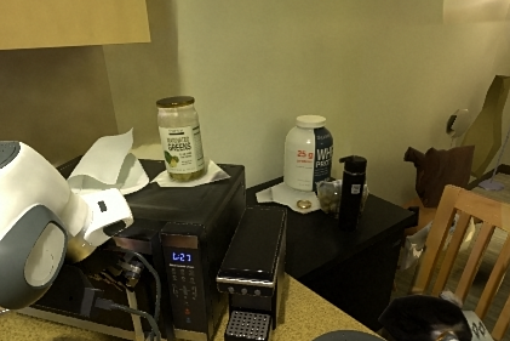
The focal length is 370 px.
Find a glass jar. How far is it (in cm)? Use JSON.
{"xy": [183, 142], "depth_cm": 81.3}
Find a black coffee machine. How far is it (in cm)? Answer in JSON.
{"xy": [250, 263], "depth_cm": 71.5}
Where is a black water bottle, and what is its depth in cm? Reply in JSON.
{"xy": [354, 198], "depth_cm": 120.0}
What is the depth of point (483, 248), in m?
1.05
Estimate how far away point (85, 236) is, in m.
0.48
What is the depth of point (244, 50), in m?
1.37
